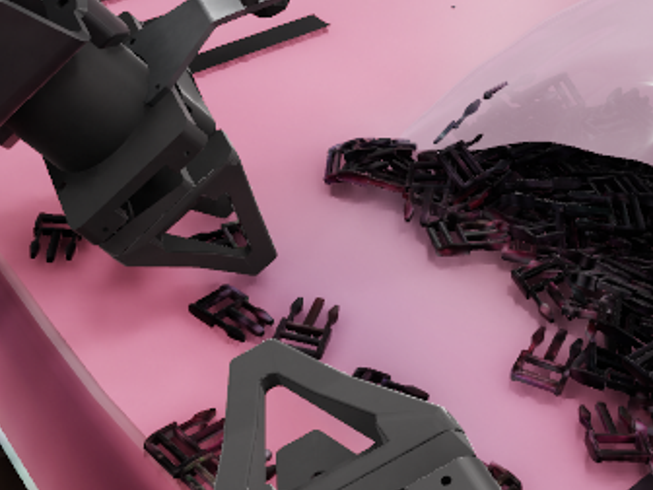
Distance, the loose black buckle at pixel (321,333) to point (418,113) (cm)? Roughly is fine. 19 centimeters
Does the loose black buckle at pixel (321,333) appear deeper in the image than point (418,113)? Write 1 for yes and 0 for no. 0
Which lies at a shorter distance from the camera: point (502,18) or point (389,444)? Point (389,444)
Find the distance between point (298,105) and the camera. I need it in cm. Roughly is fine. 82 centimeters
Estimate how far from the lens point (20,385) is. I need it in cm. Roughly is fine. 67 centimeters
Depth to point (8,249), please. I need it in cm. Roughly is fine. 71 centimeters
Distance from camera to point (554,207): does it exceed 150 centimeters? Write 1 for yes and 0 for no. 0
